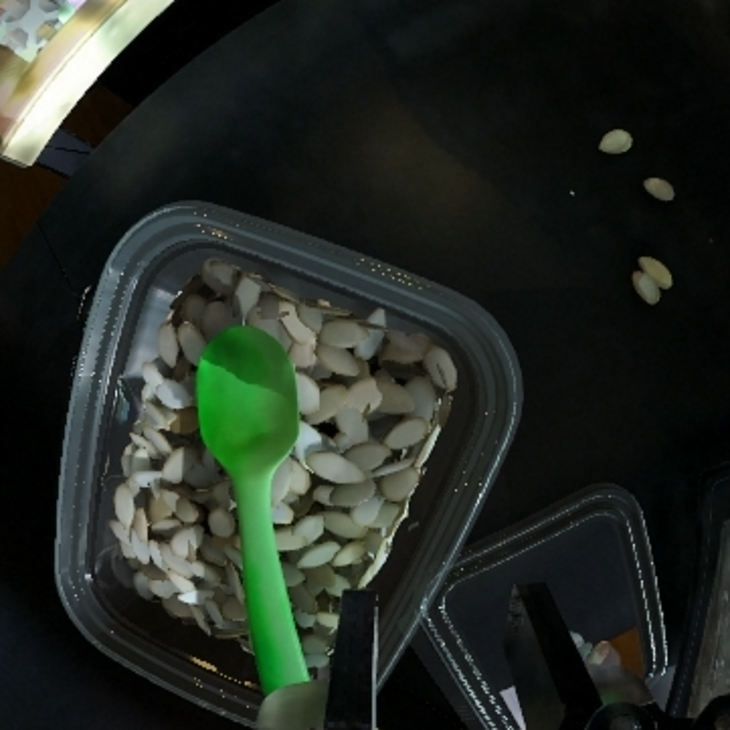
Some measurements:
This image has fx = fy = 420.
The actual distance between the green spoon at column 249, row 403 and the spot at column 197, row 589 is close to 3.4 inches.
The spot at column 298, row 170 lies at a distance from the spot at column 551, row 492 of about 7.5 inches.
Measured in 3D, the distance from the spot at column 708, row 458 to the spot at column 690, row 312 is 3.2 inches.
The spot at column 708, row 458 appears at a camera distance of 6.7 inches.
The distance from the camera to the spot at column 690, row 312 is 6.6 inches.
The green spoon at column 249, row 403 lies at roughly 5.3 inches from the camera.
